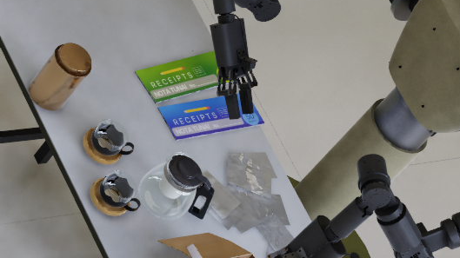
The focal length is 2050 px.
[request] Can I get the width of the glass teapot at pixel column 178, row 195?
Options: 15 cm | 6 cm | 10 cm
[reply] 15 cm
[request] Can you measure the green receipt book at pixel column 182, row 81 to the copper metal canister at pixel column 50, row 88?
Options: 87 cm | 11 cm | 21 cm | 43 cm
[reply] 43 cm
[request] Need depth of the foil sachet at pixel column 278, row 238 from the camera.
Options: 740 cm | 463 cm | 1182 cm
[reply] 463 cm
